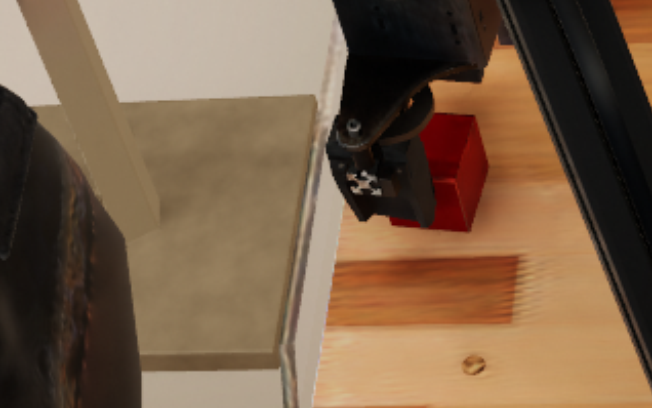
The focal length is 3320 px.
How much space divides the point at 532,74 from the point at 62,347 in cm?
60.5

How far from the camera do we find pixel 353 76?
1.06 m

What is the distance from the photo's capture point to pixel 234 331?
178.9cm

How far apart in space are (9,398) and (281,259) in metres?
0.61

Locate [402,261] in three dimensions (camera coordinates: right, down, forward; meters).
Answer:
(0.026, 0.019, 1.125)

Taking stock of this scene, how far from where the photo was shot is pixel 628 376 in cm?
107.7

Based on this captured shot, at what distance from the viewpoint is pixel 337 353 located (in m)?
1.11

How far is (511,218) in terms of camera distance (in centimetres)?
112.7

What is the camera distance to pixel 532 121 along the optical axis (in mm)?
1151

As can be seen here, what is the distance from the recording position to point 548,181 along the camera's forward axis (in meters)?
1.13

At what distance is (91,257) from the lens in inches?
54.31

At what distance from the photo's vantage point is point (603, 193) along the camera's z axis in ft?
2.36

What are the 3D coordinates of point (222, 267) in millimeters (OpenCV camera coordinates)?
(-57, 35, 1818)

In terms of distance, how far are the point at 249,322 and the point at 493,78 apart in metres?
0.64

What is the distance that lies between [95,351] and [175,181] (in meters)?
0.51

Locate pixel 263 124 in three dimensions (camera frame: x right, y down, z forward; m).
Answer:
(-0.035, -0.045, 1.876)
